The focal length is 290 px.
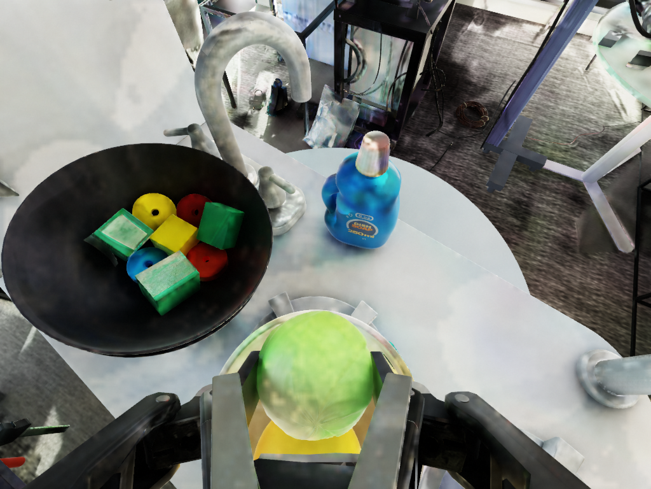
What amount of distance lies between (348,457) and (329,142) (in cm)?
199.6

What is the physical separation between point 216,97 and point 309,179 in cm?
14.1

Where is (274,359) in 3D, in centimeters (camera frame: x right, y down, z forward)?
(-2.4, 5.3, 13.5)

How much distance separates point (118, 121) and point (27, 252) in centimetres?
17.3

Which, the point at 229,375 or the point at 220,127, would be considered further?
the point at 220,127

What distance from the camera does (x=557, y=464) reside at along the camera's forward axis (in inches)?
2.98

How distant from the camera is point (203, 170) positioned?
26.9cm

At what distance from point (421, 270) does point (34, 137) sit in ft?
1.231

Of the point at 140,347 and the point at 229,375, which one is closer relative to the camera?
the point at 229,375

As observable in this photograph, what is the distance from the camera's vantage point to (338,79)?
1666 millimetres

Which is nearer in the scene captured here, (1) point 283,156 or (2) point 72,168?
(2) point 72,168

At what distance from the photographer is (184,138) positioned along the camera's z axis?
0.382 metres

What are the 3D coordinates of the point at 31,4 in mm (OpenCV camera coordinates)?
(-217, -177, 216)

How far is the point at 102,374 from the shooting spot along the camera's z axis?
25.5 cm

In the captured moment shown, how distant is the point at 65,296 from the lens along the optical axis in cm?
21.4

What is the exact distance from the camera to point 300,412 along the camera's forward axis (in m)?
0.124

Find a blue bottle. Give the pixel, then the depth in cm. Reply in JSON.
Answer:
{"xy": [351, 212], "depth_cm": 25.0}

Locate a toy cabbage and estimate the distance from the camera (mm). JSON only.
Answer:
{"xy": [318, 353], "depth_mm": 129}

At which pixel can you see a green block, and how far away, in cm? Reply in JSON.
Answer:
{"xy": [210, 230], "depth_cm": 26.0}

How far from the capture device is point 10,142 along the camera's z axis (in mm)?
247
